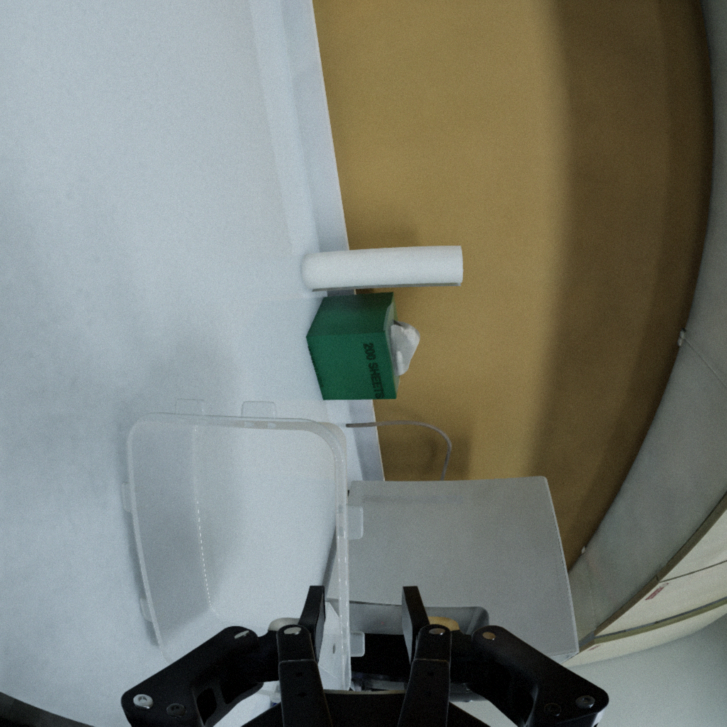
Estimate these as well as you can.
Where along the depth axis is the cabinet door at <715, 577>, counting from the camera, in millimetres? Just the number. 503
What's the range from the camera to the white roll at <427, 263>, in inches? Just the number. 18
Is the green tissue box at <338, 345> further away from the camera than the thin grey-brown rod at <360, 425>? No
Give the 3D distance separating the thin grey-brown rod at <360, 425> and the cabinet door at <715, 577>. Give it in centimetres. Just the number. 100
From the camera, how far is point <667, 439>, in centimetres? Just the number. 59
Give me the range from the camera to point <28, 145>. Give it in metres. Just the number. 0.10
